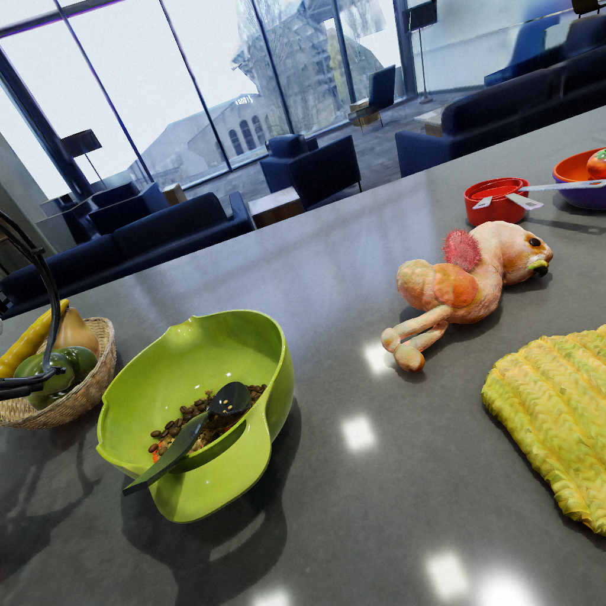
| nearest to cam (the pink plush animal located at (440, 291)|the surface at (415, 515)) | the surface at (415, 515) |
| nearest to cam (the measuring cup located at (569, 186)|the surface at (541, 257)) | the surface at (541, 257) |
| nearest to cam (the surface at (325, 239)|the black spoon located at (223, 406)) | the black spoon located at (223, 406) |
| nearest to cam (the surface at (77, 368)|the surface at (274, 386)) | the surface at (274, 386) |
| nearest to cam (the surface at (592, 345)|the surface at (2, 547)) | the surface at (592, 345) |
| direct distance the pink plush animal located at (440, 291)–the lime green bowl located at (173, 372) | 31.0cm |
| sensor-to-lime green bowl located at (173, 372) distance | 40.5cm |
